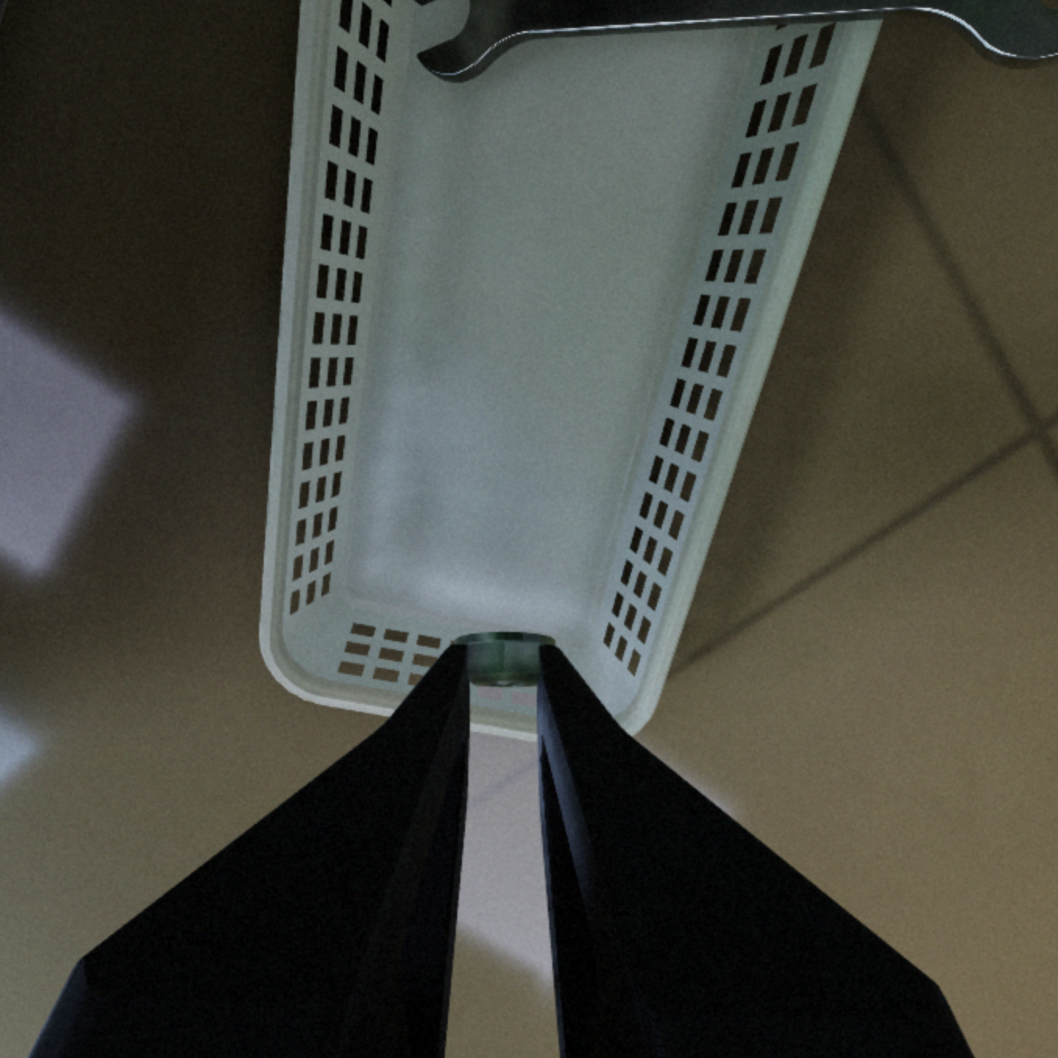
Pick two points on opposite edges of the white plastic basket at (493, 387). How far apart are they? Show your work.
Real span: about 12.9 cm
Edges: (279, 333), (764, 380)
Apparent span = sqrt((764 - 279)^2 + (380 - 333)^2) = 487 px
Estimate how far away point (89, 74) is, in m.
0.208
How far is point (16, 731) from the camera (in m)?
0.300
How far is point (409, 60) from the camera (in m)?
0.201
